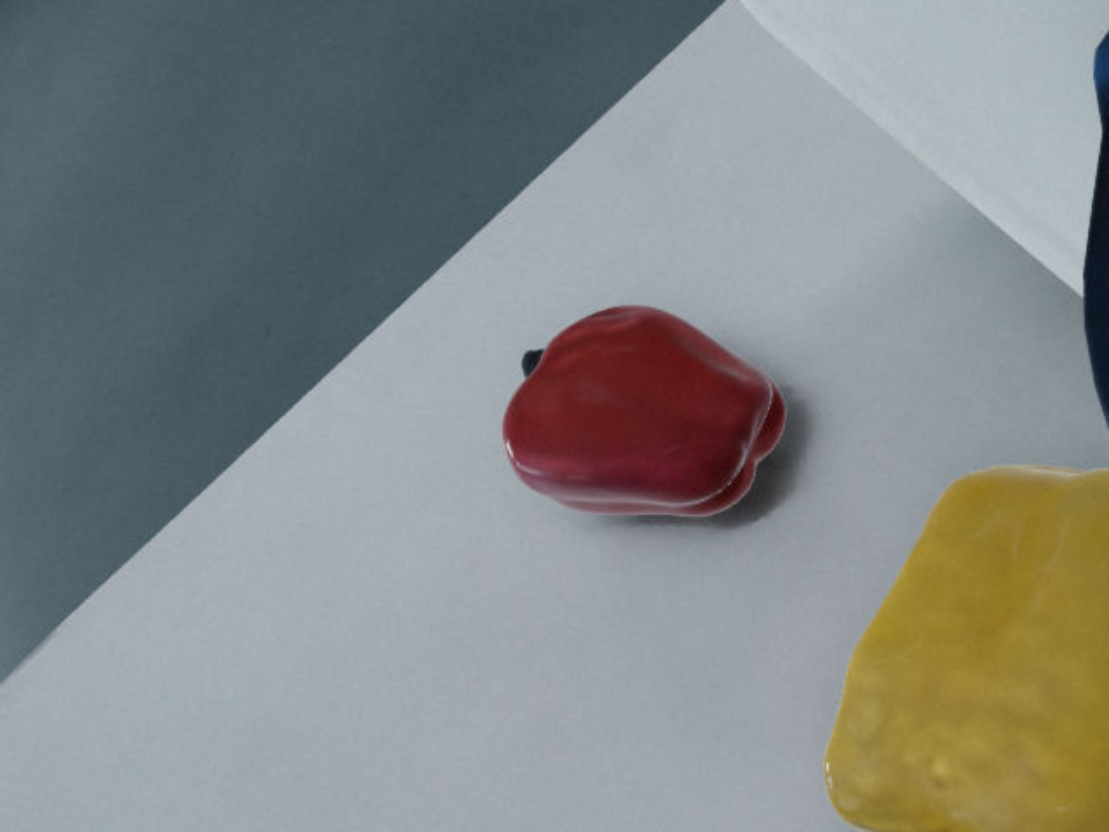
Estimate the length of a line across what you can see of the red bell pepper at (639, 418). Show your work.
Physical size ≈ 6.2 cm
Opposite edges: (593, 512), (688, 322)
Size in pixels = √((688 − 593)² + (512 − 322)²) = 212 px
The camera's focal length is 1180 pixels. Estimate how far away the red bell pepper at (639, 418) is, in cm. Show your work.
Distance from the camera = focal length × physical size ÷ size in pixels = 1180 × 6.2 ÷ 212 = 34.5 cm
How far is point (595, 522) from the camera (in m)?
0.38
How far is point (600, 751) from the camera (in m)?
0.34
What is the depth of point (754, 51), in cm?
42.2
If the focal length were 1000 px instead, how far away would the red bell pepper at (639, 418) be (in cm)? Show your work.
Distance from the camera = focal length × physical size ÷ size in pixels = 1000 × 6.2 ÷ 212 = 29.2 cm
